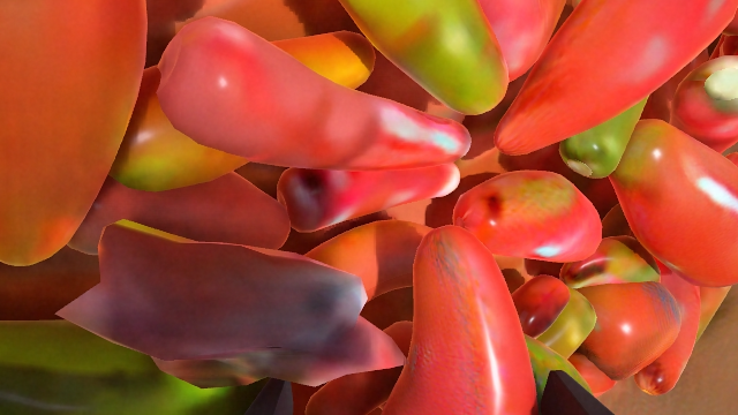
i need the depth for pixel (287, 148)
0.102 meters
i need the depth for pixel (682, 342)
0.188 meters
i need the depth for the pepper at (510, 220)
0.148 meters
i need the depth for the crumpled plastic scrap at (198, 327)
0.072 meters
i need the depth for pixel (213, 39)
0.087 meters
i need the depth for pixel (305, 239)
0.161 meters
